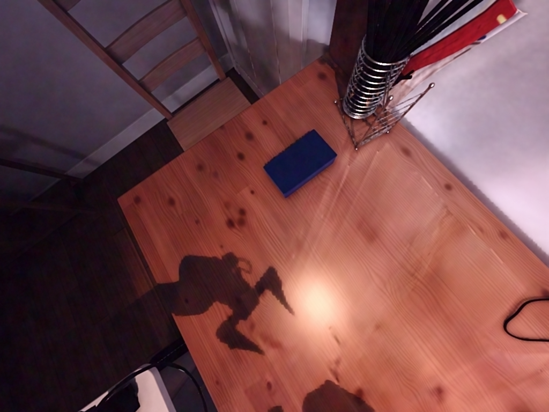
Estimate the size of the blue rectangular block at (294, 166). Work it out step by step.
True size ≈ 15.4 cm
Edges: (273, 183), (326, 143)
Apparent size = √((326 − 273)² + (183 − 143)²) = 66 px
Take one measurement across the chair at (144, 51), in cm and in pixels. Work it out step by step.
True size ≈ 37.5 cm
Edges: (119, 76), (192, 5)
Apparent size = √((192 − 119)² + (76 − 5)²) = 102 px
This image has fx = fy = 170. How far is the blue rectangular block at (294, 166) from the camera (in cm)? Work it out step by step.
Distance from the camera = focal length × true size / apparent size = 170 × 15.4 / 66 = 39.7 cm
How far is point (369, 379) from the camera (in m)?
0.348
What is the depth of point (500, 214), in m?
0.374
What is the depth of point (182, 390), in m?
0.555
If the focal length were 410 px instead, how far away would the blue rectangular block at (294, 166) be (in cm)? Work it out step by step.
Distance from the camera = focal length × true size / apparent size = 410 × 15.4 / 66 = 95.7 cm
